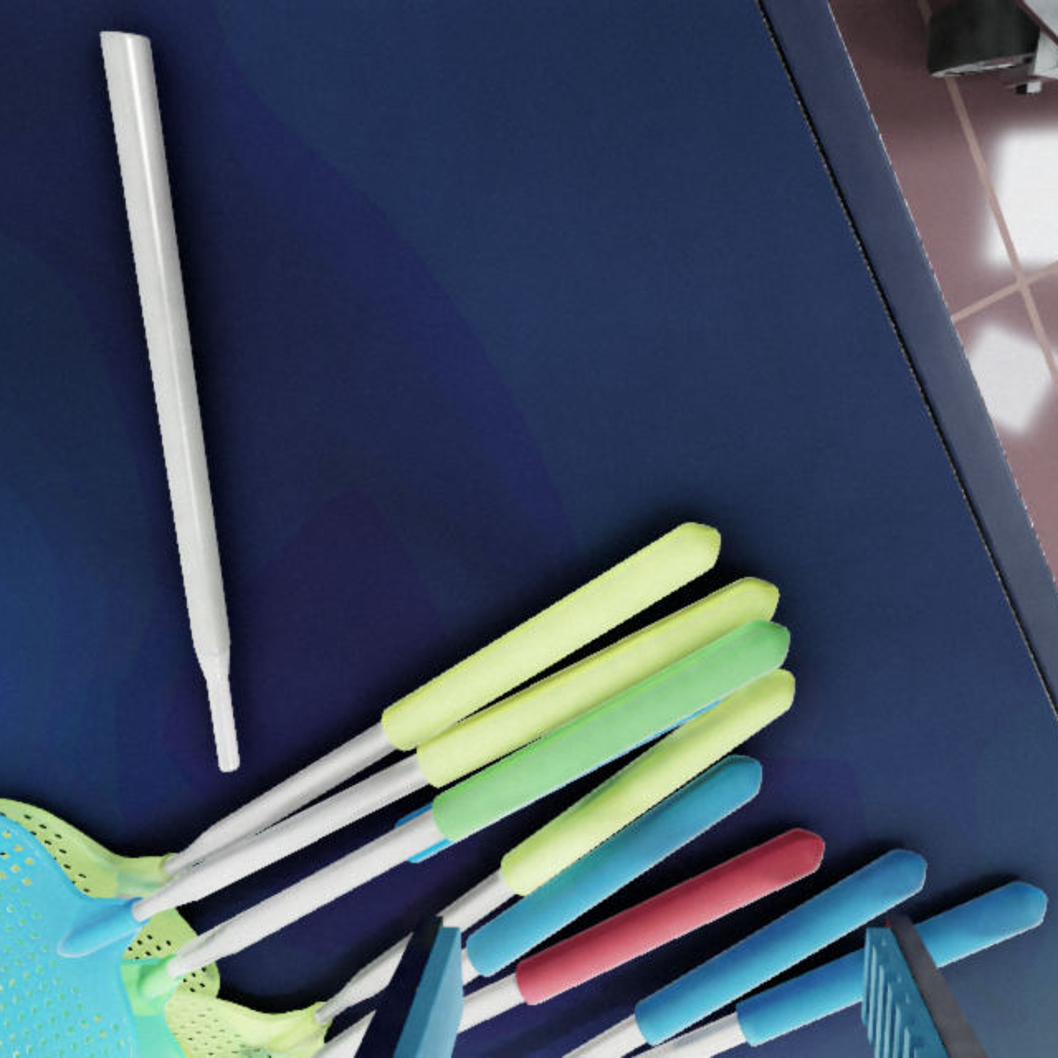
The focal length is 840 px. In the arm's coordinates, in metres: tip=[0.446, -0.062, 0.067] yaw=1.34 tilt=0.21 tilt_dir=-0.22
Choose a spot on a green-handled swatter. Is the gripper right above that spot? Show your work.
Green-handled swatter: at (642, 701)
Where the gripper would land: (657, 732)
Error right in the image ≈ -0.003 m
Error up in the image ≈ 0.009 m
Image right, in the arm's axes = (cos(yaw), sin(yaw)) = (cos(1.34), sin(1.34)) = (0.229, 0.973)
Image up, in the arm's axes = (-sin(yaw), cos(yaw)) = (-0.973, 0.229)
Move = error right × image right + error up × image up = -0.003 × (0.229, 0.973) + 0.009 × (-0.973, 0.229) = (-0.009, -0.001) m
Goal = tip + move = (0.446, -0.062) + (-0.009, -0.001) = (0.437, -0.063) m
Length of the move = √((-0.009)² + (-0.001)²) = 0.009 m
Lined up (within 0.02 m)? 0.009 < 0.02, so yes
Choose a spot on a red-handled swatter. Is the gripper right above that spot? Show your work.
Red-handled swatter: at (800, 855)
Where the gripper would land: (657, 732)
Error right in the image ≈ 0.039 m
Error up in the image ≈ -0.047 m
Image right, in the arm's axes = (cos(yaw), sin(yaw)) = (cos(1.34), sin(1.34)) = (0.229, 0.973)
Image up, in the arm's axes = (-sin(yaw), cos(yaw)) = (-0.973, 0.229)
Move = error right × image right + error up × image up = 0.039 × (0.229, 0.973) + (-0.047) × (-0.973, 0.229) = (0.055, 0.027) m
Goal = tip + move = (0.446, -0.062) + (0.055, 0.027) = (0.501, -0.035) m
Length of the move = √(0.055² + 0.027²) = 0.061 m
Lined up (within 0.02 m)? 0.061 ≥ 0.02, so no
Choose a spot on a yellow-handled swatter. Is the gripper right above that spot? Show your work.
Yellow-handled swatter: at (521, 862)
Where the gripper would land: (657, 732)
Error right in the image ≈ -0.035 m
Error up in the image ≈ -0.050 m
Image right, in the arm's axes = (cos(yaw), sin(yaw)) = (cos(1.34), sin(1.34)) = (0.229, 0.973)
Image up, in the arm's axes = (-sin(yaw), cos(yaw)) = (-0.973, 0.229)
Move = error right × image right + error up × image up = -0.035 × (0.229, 0.973) + (-0.050) × (-0.973, 0.229) = (0.041, -0.046) m
Goal = tip + move = (0.446, -0.062) + (0.041, -0.046) = (0.487, -0.108) m
Length of the move = √(0.041² + (-0.046)²) = 0.062 m
Lined up (within 0.02 m)? 0.062 ≥ 0.02, so no
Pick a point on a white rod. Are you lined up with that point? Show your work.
White rod: at (134, 83)
Where the gripper would land: (657, 732)
Error right in the image ≈ -0.098 m
Error up in the image ≈ 0.134 m
Image right, in the arm's axes = (cos(yaw), sin(yaw)) = (cos(1.34), sin(1.34)) = (0.229, 0.973)
Image up, in the arm's axes = (-sin(yaw), cos(yaw)) = (-0.973, 0.229)
Move = error right × image right + error up × image up = -0.098 × (0.229, 0.973) + 0.134 × (-0.973, 0.229) = (-0.153, -0.065) m
Goal = tip + move = (0.446, -0.062) + (-0.153, -0.065) = (0.293, -0.127) m
Length of the move = √((-0.153)² + (-0.065)²) = 0.166 m
Lined up (within 0.02 m)? 0.166 ≥ 0.02, so no
